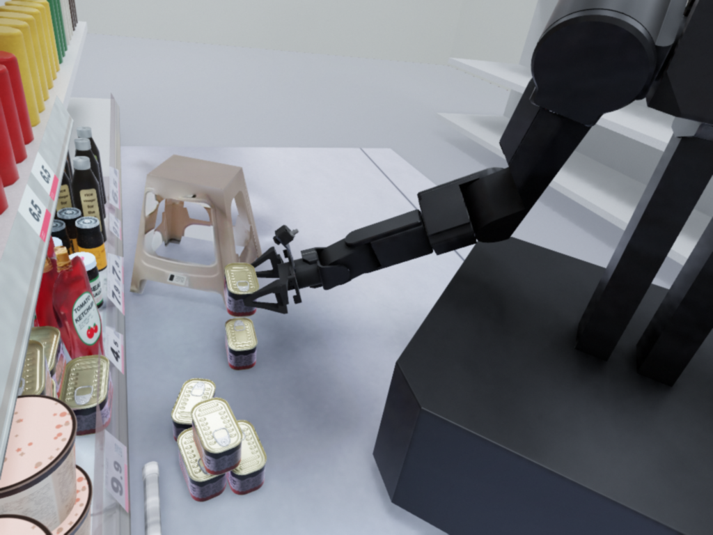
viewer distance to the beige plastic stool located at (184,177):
103 centimeters
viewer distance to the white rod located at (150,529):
66 centimeters
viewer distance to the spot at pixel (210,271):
107 centimeters
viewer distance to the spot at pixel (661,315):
73 centimeters
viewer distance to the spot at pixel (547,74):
53 centimeters
